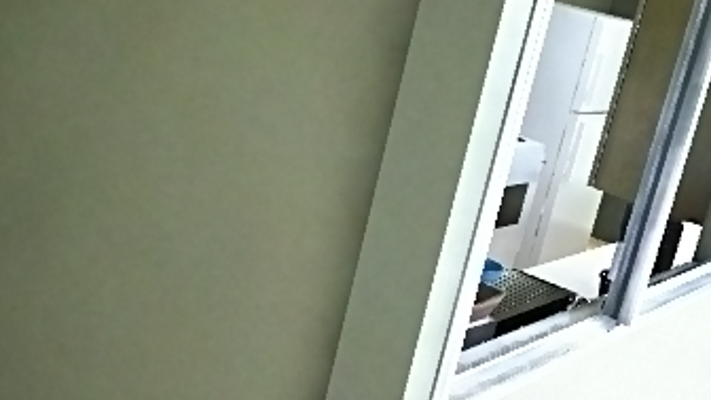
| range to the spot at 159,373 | 1.85 meters |
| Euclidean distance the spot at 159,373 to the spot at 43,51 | 0.64 meters |
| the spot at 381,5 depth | 1.52 meters |
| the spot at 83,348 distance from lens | 1.96 meters |
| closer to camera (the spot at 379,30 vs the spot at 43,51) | the spot at 379,30 |
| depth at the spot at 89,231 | 1.93 meters |
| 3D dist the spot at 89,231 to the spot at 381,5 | 0.75 meters |
